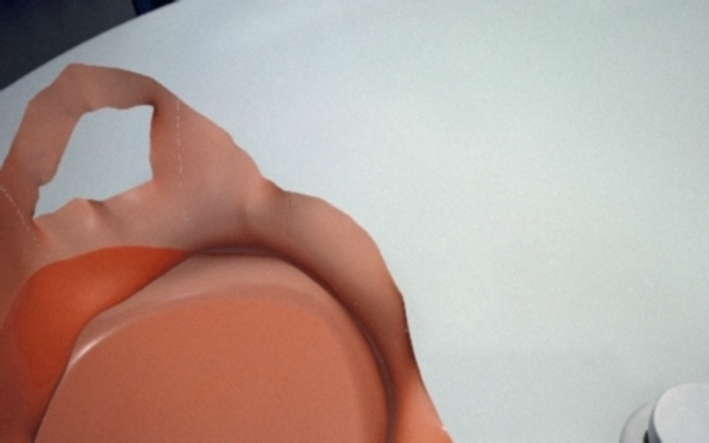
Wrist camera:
What's the depth to the spot at pixel [597, 378]? (in centimeters) No need to be exact.
Answer:
Roughly 45cm
what is distance of the spot at pixel [457, 159] to the camera
(in centimeters) No need to be exact.
Answer:
Roughly 57cm
How far does the camera sit from the spot at pixel [632, 21]? (in centimeters) No need to be exact.
Answer:
Roughly 66cm
From the camera, how far is the spot at pixel [406, 35]? (in centimeters) No need to be exact.
Answer:
Roughly 67cm
Depth of the spot at pixel [342, 182] from the viewer? (in centimeters) No need to be exact.
Answer:
Roughly 56cm
How far from the camera would you say the spot at pixel [391, 74] is? (in centimeters) No need to be exact.
Answer:
Roughly 63cm
How distant is the spot at pixel [349, 205] from the spot at pixel [457, 159]? (in centimeters) No need to be exact.
Answer:
Roughly 8cm
how about the spot at pixel [349, 205], is it farther than 110cm from the camera
Answer:
No
